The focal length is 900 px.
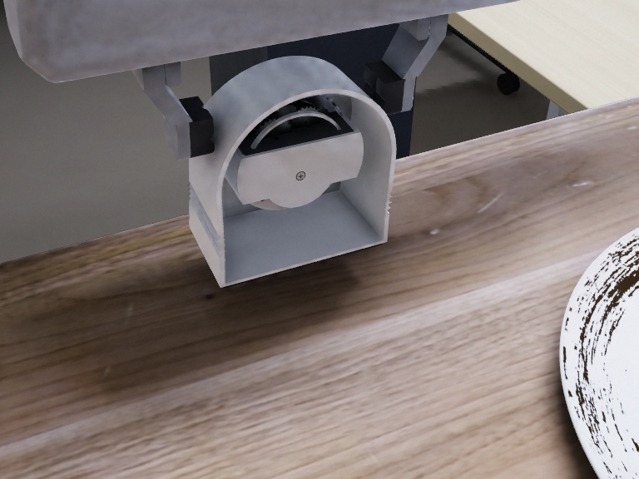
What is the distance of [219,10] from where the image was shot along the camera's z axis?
0.299 m

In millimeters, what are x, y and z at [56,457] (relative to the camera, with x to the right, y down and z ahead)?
(-98, 81, 334)

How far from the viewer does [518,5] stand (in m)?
1.233

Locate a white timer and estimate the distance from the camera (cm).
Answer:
(314, 124), 37.1 cm

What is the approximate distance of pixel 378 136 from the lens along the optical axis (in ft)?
1.239

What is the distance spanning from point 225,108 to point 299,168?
40mm

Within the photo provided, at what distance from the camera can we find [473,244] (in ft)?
1.427

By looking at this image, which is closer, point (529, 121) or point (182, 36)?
point (182, 36)

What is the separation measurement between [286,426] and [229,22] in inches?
6.03

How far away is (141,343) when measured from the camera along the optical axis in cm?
38.0

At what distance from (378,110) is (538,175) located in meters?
0.159

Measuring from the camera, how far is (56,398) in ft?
1.168

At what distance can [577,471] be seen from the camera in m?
0.333

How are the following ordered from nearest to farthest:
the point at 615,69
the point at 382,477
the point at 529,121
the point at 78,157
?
1. the point at 382,477
2. the point at 615,69
3. the point at 78,157
4. the point at 529,121

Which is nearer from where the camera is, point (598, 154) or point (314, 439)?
point (314, 439)

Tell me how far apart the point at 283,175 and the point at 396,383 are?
96 millimetres

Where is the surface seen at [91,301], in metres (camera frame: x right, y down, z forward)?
(-0.102, 0.028, 0.400)

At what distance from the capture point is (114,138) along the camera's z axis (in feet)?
6.845
